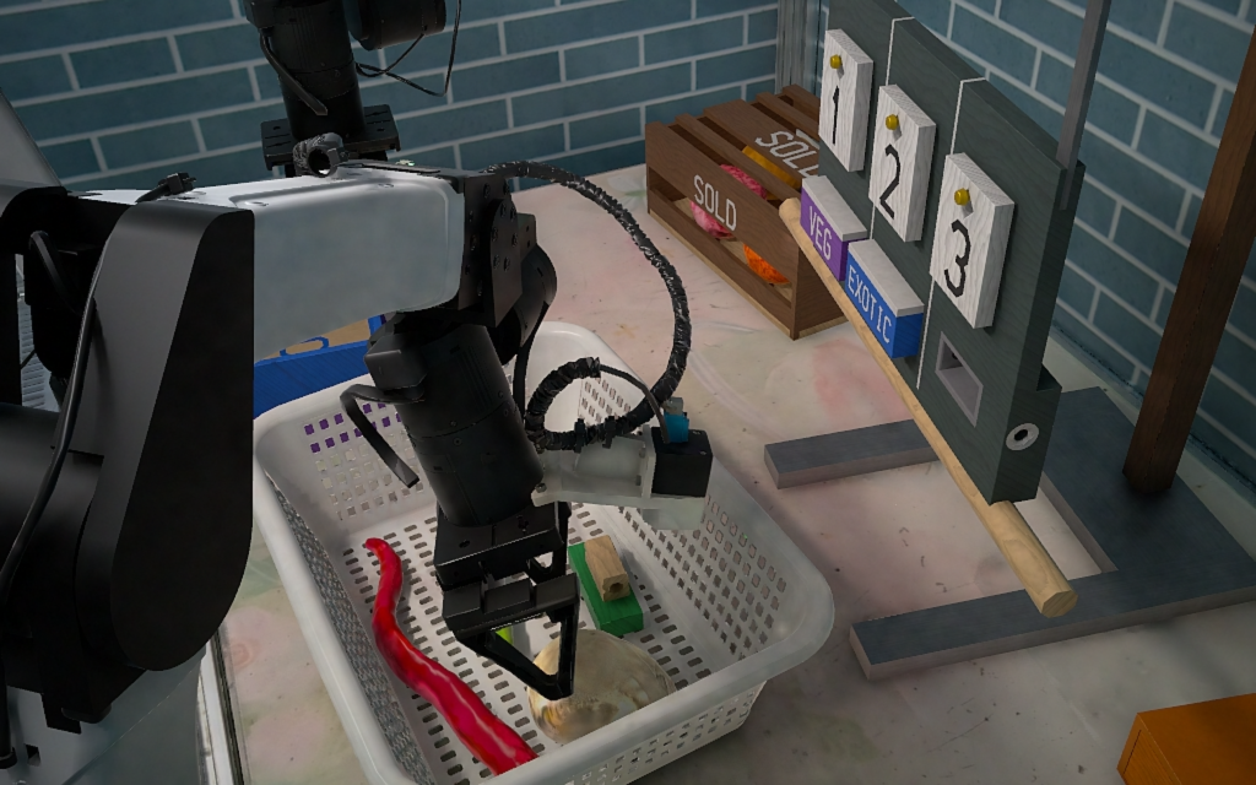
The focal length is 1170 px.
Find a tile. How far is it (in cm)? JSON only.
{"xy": [848, 113], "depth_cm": 67.9}
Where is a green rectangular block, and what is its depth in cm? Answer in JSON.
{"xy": [607, 578], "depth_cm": 74.7}
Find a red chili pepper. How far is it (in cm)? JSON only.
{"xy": [497, 753], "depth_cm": 66.6}
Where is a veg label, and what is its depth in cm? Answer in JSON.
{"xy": [828, 218], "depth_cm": 72.8}
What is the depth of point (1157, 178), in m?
0.89
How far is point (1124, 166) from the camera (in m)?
0.92
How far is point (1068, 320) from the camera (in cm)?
102.8
